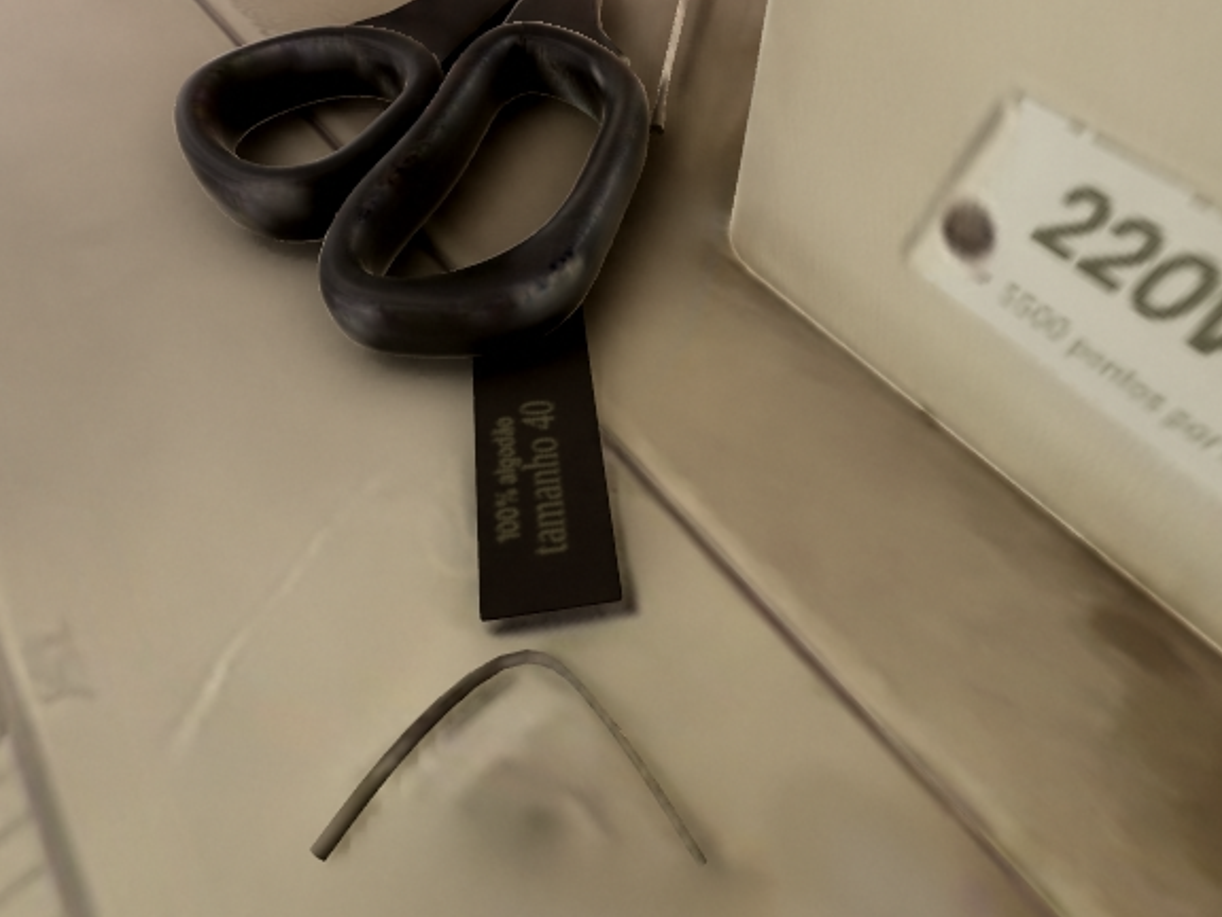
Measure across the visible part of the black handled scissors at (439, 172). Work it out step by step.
True size ~ 6.4 cm
Opposite edges: (273, 239), (644, 91)
Size in pixels = sqrt((644 - 273)**2 + (239 - 91)**2) = 399 px
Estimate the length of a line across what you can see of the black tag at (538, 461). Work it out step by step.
True size ~ 1.6 cm
Opposite edges: (475, 470), (602, 453)
Size in pixels = sqrt((602 - 475)**2 + (470 - 453)**2) = 128 px
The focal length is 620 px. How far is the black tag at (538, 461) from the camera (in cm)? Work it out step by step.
Depth = focal length * true size / size in pixels = 620 * 1.6 / 128 = 7.8 cm
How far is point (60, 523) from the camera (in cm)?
7.5
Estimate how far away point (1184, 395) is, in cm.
6.1
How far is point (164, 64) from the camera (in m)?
0.12
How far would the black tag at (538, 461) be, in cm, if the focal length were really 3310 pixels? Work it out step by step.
Depth = focal length * true size / size in pixels = 3310 * 1.6 / 128 = 41.4 cm
